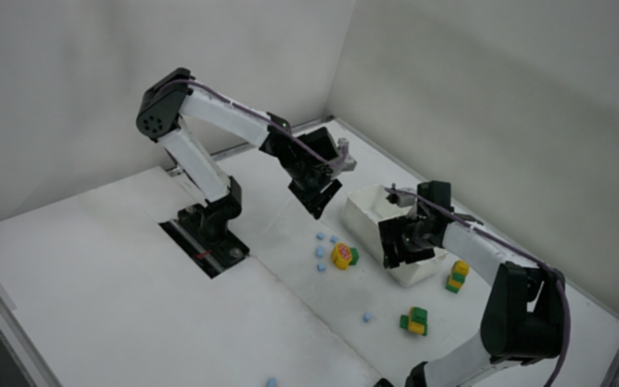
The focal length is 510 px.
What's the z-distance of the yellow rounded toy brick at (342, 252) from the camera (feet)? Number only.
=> 4.1
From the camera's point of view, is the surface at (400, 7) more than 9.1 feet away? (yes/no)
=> No.
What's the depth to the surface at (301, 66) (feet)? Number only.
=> 5.4
